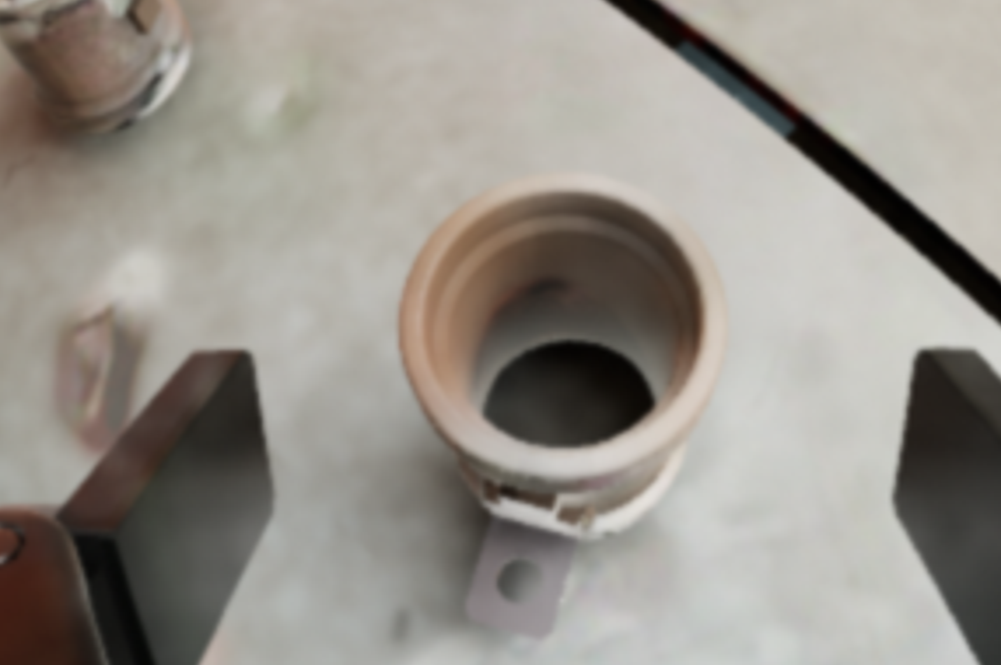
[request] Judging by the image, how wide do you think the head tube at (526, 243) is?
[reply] Approx. 49 mm.
